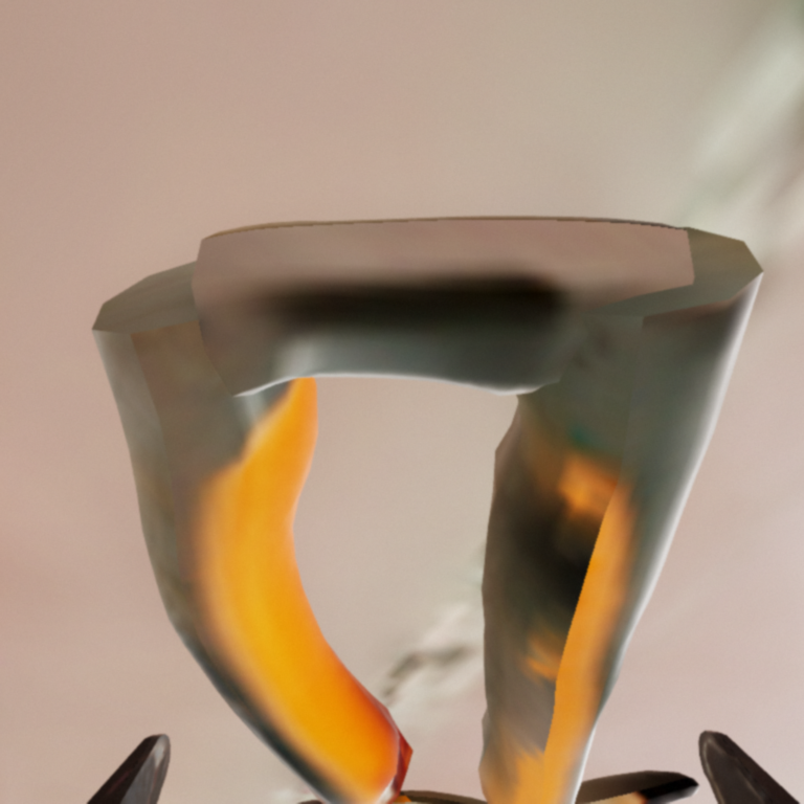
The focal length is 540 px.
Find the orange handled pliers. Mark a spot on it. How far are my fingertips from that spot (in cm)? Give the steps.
Where the fingertips would meet: pixel (432, 700), depth ≈ 10.0 cm
Orange handled pliers: pixel (620, 309), depth ≈ 4.3 cm
Forward = object depth - fingertip depth = 4.3 - 10.0 = -5.7 cm
Right of the fingertips ≈ 1.1 cm
Down from the fingertips ≈ -6.3 cm
Total distance = sqrt(forward^2 + right^2 + down^2) = sqrt((-5.7)^2 + 1.1^2 + (-6.3)^2) = 8.6 cm
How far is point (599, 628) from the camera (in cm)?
6.6
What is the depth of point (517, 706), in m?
0.085
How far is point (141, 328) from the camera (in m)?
0.044
